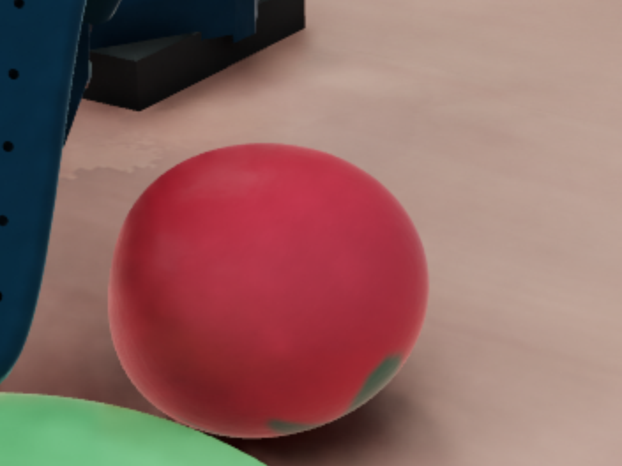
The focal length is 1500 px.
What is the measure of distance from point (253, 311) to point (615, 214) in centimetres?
13.0

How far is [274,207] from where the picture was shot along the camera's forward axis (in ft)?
0.72

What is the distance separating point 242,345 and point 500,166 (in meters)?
0.14

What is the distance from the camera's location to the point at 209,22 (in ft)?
1.29

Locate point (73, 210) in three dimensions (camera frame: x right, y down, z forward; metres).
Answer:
(-0.052, -0.005, 0.326)

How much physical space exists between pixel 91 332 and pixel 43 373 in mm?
16

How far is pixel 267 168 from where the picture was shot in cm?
22.4

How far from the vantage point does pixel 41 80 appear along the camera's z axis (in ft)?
0.66

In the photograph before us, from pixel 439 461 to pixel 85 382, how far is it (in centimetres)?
6.5

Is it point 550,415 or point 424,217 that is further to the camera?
point 424,217

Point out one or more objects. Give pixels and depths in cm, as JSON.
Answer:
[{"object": "red tomato", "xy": [271, 235], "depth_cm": 21.6}]

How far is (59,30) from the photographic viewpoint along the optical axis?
0.667 feet

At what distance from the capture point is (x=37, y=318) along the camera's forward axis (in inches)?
11.13

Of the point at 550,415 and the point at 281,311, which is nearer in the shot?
the point at 281,311

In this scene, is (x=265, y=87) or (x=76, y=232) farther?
(x=265, y=87)

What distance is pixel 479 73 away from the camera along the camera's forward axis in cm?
40.2

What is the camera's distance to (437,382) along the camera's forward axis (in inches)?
10.25

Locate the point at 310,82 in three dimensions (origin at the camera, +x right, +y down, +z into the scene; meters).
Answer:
(0.000, -0.040, 0.398)
